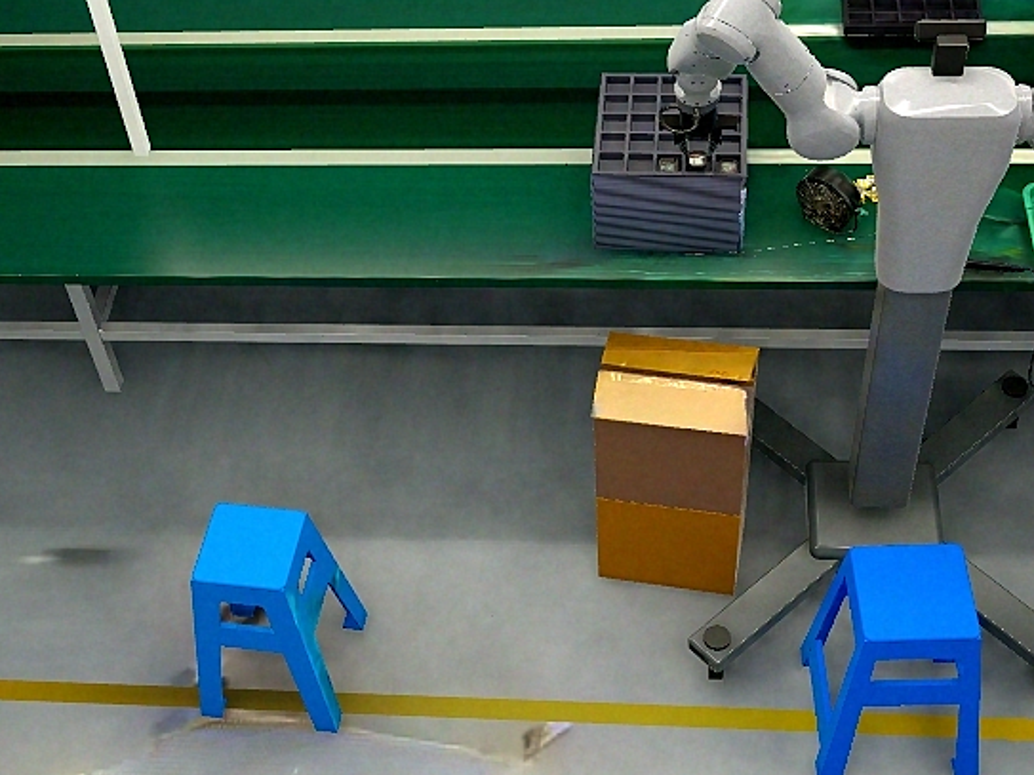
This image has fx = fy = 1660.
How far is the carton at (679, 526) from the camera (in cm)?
350.2
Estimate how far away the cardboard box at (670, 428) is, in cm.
351.8
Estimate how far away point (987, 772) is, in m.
3.318
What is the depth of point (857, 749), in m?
3.374
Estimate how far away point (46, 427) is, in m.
4.117
